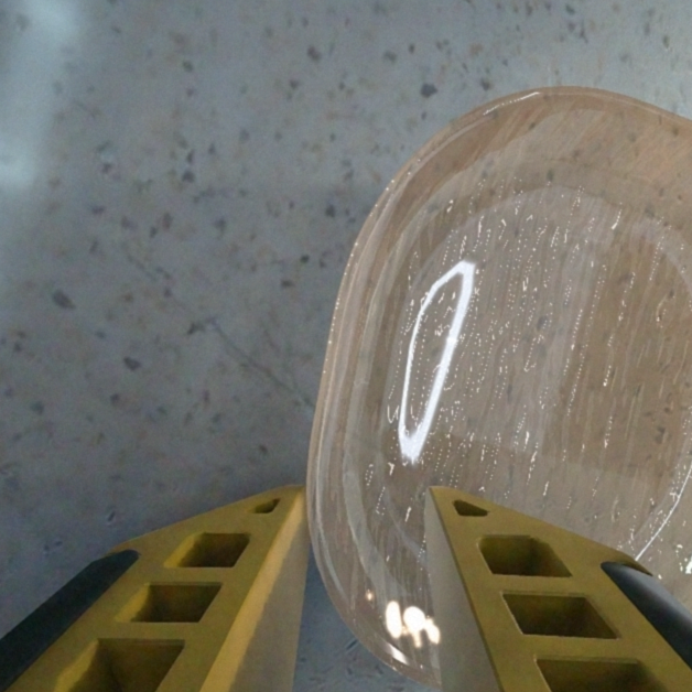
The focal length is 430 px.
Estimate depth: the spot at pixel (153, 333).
9.5 cm
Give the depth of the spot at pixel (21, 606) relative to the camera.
9.5 cm
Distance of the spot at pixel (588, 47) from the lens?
11.3 cm
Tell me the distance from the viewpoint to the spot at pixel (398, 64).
10.2 cm
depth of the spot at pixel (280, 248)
10.0 cm
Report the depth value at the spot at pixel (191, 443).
10.0 cm
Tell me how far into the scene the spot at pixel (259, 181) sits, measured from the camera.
9.7 cm
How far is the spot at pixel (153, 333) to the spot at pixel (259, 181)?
4.2 cm
